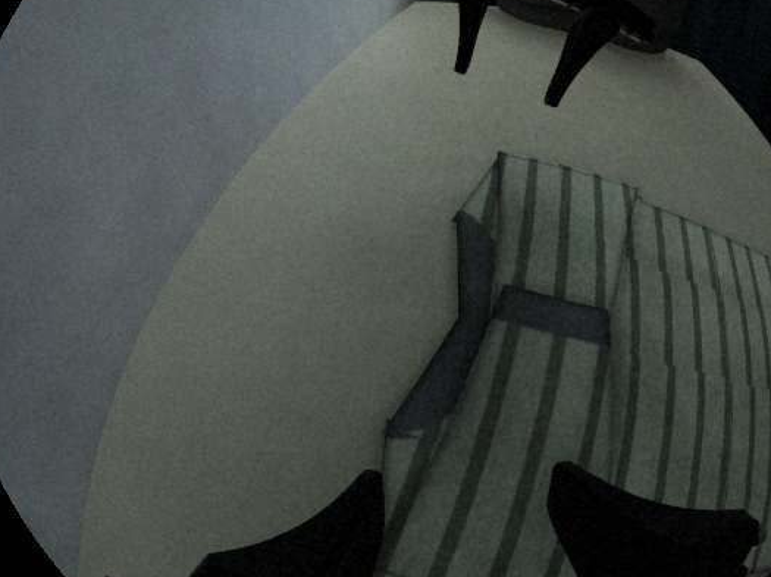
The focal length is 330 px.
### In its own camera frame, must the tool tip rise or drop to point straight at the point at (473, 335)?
Up.

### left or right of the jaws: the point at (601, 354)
Right.

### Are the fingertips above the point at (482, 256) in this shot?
No.

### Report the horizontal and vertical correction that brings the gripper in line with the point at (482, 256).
19 millimeters to the right; 85 millimeters up.

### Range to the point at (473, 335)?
Roughly 177 millimeters.

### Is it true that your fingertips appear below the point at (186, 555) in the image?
No.

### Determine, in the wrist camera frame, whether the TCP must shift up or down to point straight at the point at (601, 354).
Up.

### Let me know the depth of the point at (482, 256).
Roughly 205 millimeters.

